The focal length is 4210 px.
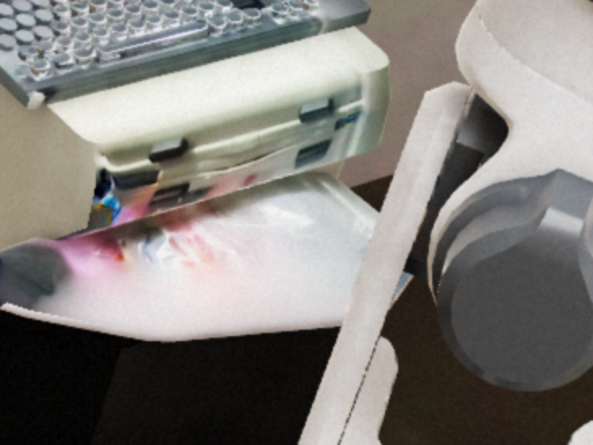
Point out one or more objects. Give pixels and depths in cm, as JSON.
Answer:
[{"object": "keyboard", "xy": [86, 10], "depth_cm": 357.5}]

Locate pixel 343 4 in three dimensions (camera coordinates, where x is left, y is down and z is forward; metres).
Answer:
(-0.041, -0.192, 3.710)

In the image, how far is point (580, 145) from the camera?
299.0 cm

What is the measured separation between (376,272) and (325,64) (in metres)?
0.578

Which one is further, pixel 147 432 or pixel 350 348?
pixel 147 432

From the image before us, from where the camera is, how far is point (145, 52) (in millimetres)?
3556

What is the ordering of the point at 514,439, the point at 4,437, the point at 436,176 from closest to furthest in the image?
the point at 436,176 < the point at 4,437 < the point at 514,439

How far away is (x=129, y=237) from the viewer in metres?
3.559

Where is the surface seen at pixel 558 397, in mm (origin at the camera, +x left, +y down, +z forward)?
(-269, 179, 4330)

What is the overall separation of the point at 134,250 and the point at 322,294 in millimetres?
174

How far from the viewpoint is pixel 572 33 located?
117.77 inches

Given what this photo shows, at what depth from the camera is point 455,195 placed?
3026mm

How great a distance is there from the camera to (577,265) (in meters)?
2.937

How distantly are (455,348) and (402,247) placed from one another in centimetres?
13.5

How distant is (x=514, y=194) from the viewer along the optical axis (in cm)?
298.9

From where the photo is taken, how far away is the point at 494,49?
9.933 ft

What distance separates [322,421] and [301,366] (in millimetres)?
639

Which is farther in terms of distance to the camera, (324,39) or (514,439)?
(514,439)
